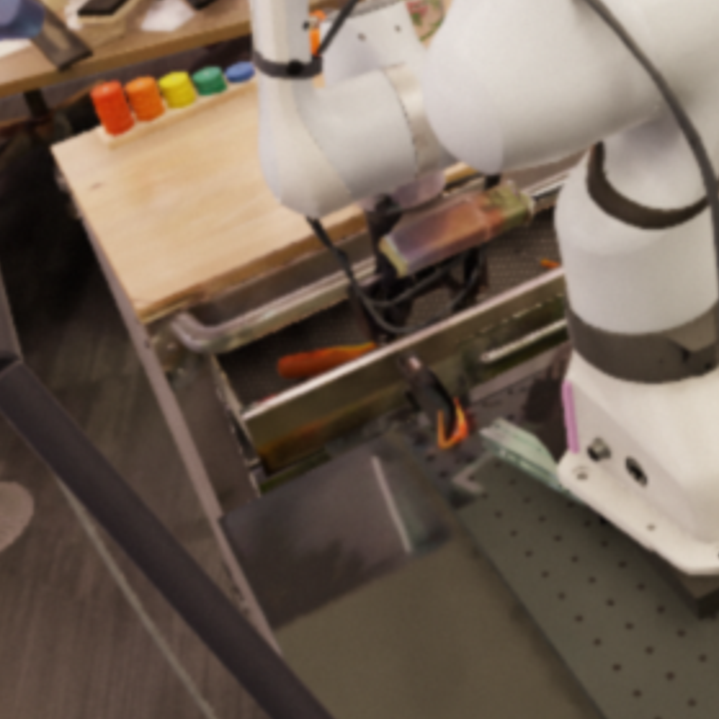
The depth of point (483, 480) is 106.7 centimetres.
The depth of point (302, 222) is 129.9 centimetres.
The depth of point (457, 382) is 125.3 centimetres.
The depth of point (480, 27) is 76.7 centimetres.
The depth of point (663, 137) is 84.2 centimetres.
